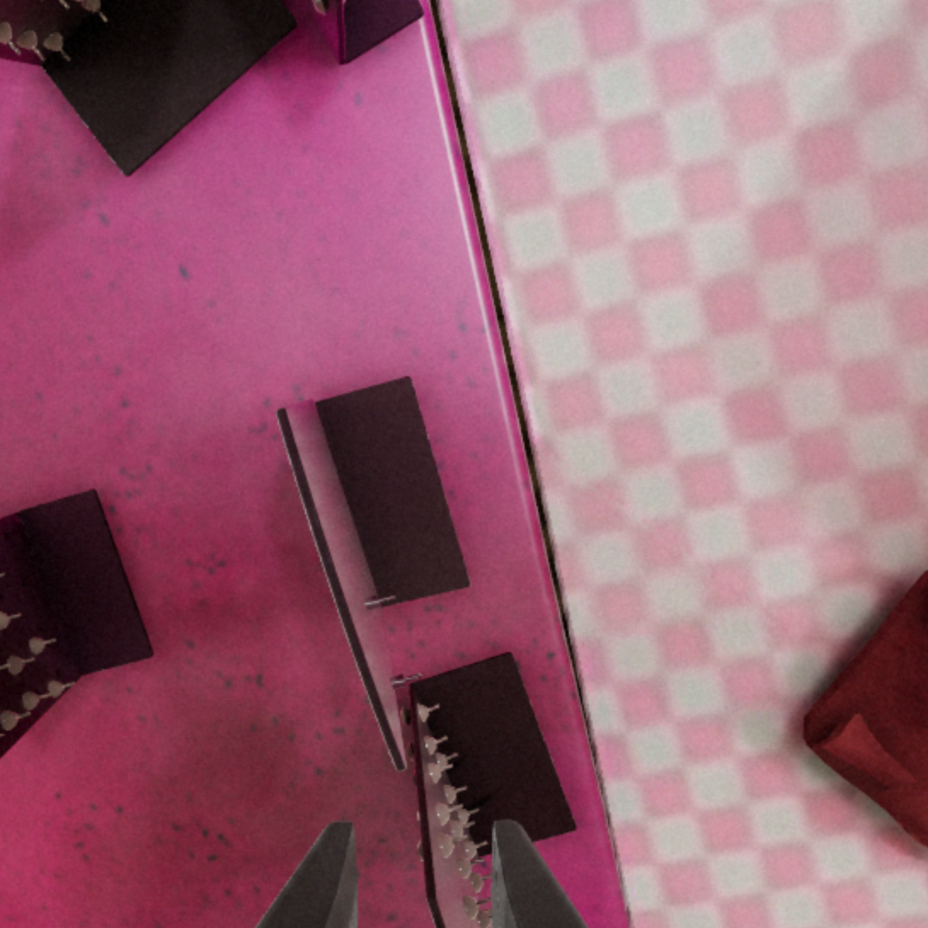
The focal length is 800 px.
Q1. Determine which is closer to the fingertips between the spot at pixel 41,11 and the black stud display stand at pixel 470,734.
A: the spot at pixel 41,11
B: the black stud display stand at pixel 470,734
A1. B: the black stud display stand at pixel 470,734

Q2. The spot at pixel 290,590, relative to the gripper: left side or right side?
A: left
B: right
A2. A: left

Q3. What's the approach distance from the fingertips to the spot at pixel 290,590?
A: 55.9 centimeters
B: 6.2 centimeters
C: 26.8 centimeters
D: 12.9 centimeters
A3. D: 12.9 centimeters

